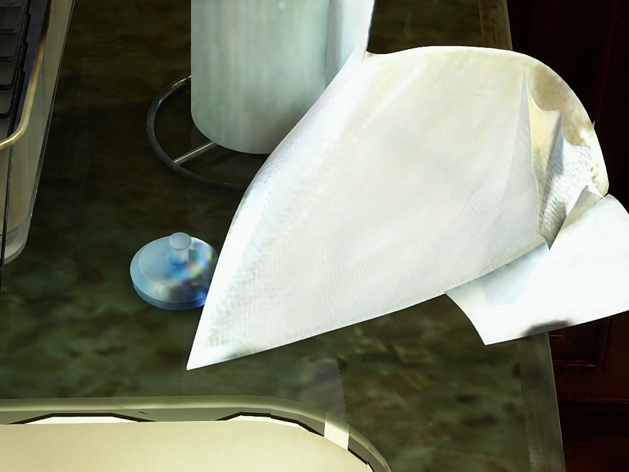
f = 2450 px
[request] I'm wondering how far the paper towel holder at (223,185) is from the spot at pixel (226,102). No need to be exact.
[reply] 5 cm
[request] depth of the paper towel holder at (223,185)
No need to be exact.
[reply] Roughly 150 cm from the viewpoint.
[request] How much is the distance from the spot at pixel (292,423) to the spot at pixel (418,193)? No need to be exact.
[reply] About 16 cm, straight-line.
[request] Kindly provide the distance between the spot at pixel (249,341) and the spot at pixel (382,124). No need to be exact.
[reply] Around 15 cm, point to point.
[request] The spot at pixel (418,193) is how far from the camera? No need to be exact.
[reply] Around 143 cm.
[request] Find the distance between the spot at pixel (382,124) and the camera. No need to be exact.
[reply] Maybe 142 cm.
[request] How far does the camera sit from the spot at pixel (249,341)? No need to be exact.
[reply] Somewhere near 140 cm.
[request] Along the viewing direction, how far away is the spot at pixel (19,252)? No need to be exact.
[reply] The depth is 139 cm.
